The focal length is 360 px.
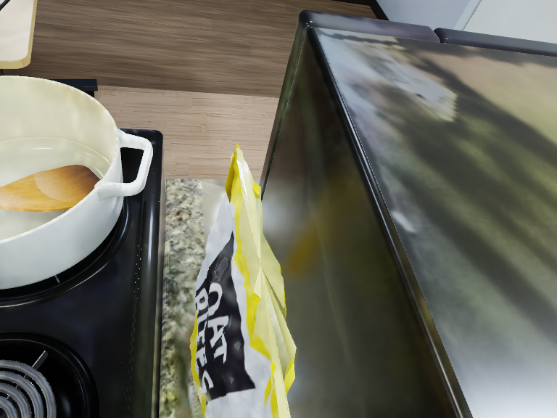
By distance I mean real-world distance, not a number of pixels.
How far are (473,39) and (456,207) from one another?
0.228m

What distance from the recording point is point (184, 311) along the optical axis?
1.558 feet

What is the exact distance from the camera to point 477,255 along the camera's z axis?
0.175 m

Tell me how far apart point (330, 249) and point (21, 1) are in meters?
0.918

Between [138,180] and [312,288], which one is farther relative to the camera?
[138,180]

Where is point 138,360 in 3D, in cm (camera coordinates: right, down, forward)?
(-14.7, 16.0, 37.7)

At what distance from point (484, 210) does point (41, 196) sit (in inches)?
18.34

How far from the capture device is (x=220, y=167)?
5.866 ft

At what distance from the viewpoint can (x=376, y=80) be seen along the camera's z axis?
25.4 cm

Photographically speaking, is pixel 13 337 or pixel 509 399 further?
pixel 13 337

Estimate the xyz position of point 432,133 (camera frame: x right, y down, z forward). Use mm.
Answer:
(99, -49, 230)

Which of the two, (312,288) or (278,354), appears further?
(312,288)

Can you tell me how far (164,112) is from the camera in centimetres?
195.0

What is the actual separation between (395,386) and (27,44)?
0.848 meters

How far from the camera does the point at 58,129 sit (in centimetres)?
48.8

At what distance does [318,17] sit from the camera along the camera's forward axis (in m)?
0.297

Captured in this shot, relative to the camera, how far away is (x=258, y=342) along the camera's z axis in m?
0.230
